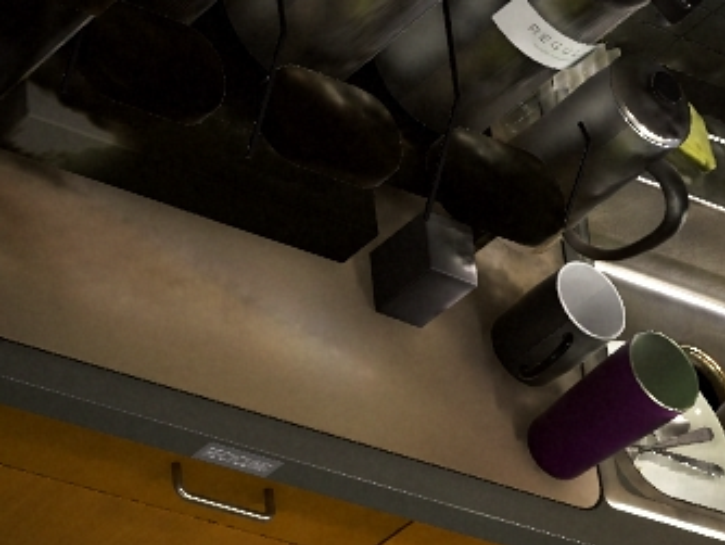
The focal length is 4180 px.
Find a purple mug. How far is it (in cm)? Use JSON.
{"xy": [630, 413], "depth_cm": 371.5}
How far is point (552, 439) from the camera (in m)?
3.77
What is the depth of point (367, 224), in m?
3.71
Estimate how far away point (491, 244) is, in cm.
390.5
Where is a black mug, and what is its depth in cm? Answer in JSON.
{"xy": [545, 346], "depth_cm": 379.5}
